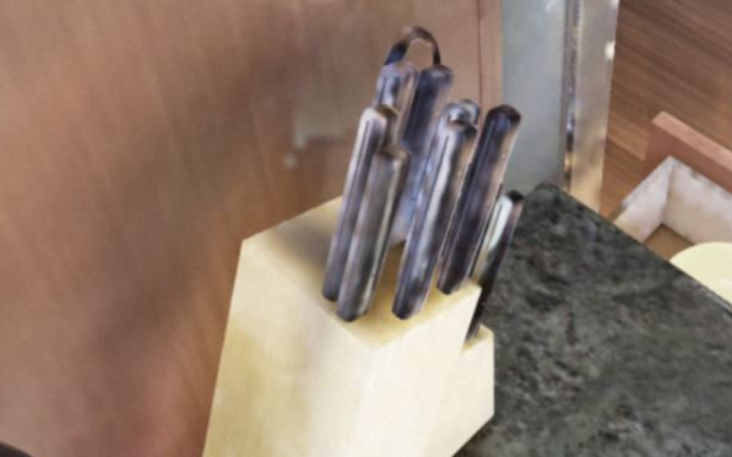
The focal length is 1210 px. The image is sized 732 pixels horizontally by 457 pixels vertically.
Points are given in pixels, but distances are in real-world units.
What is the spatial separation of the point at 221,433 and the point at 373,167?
257 mm

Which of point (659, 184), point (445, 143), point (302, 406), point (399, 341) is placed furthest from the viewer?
point (659, 184)

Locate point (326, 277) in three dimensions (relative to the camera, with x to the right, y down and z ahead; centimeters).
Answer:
(-2.1, 2.6, 66.0)

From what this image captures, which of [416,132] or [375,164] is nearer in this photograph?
[375,164]

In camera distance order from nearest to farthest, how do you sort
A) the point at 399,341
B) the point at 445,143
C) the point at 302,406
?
1. the point at 445,143
2. the point at 399,341
3. the point at 302,406

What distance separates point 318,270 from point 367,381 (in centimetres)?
7.1

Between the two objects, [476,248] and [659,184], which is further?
[659,184]

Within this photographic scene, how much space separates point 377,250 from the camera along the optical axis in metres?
0.627

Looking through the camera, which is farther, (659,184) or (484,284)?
(659,184)

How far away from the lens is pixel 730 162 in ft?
3.427

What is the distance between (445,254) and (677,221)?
1.701ft

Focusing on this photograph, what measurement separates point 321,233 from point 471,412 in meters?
0.182

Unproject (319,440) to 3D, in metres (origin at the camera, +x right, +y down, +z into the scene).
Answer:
(-0.026, 0.121, 0.701)

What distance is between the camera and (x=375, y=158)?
1.951 feet

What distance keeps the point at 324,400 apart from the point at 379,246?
0.109 meters

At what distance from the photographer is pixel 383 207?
606 mm

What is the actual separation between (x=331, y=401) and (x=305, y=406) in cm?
2.5

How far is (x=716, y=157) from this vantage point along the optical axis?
104.9 cm

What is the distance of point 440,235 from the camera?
632mm

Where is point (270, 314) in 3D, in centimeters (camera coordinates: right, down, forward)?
(-5.4, 4.9, 69.5)

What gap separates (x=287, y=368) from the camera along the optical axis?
2.298 feet

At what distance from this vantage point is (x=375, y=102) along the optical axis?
642mm

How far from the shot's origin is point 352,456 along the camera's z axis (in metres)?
0.697
